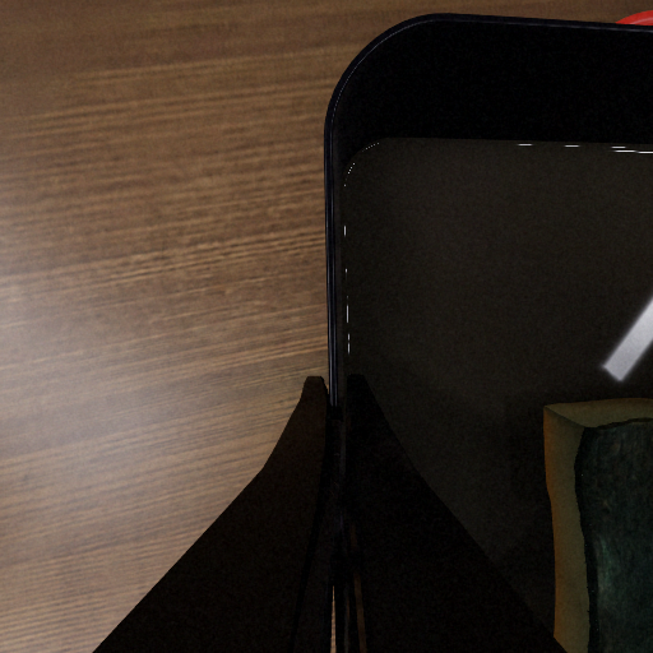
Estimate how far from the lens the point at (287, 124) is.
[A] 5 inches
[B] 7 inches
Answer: B
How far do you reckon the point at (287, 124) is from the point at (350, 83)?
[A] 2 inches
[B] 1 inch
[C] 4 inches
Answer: C
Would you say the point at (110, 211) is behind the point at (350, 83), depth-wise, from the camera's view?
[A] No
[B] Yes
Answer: B
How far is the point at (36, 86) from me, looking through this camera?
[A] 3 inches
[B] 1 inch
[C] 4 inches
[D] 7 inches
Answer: D
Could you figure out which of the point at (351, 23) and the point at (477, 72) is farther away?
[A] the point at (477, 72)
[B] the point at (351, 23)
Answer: B
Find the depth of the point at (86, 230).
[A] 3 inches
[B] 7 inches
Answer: B
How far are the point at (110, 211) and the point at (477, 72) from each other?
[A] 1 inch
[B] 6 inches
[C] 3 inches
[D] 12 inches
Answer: B
